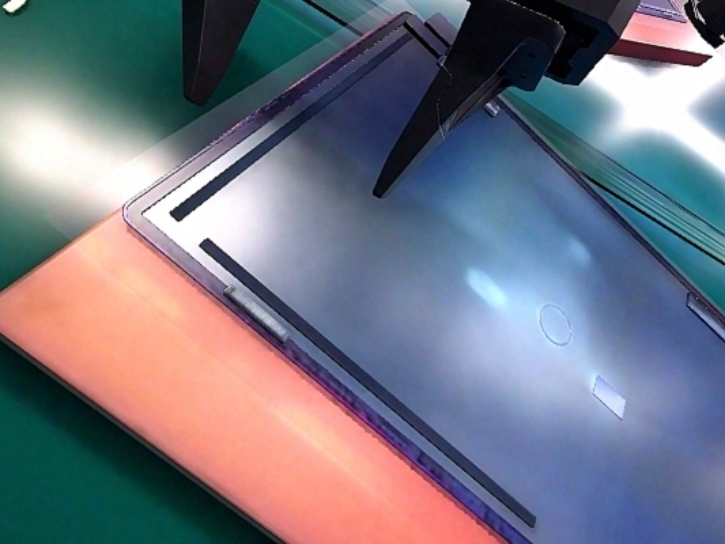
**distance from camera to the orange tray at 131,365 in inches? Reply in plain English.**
Around 5.6 in.

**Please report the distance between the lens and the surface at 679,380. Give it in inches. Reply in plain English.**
Estimated at 10.4 in.

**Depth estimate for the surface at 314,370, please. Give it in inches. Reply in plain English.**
Close to 6.5 in.

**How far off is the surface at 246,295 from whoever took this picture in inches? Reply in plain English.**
Around 6.5 in.

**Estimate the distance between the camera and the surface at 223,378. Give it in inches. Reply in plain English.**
6.0 in.

